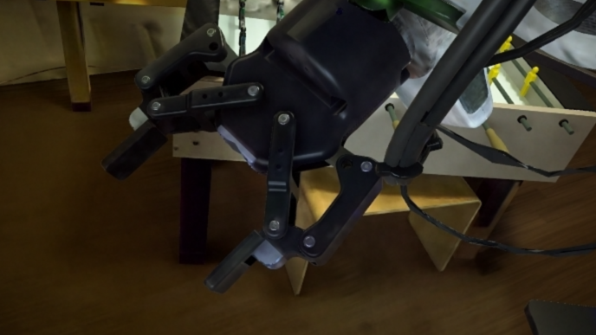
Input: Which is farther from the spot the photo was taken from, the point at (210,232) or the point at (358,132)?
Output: That would be the point at (210,232).
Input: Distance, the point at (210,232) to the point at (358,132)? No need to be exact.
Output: Just about 0.8 m.
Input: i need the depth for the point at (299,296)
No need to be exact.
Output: Estimated at 1.9 m.
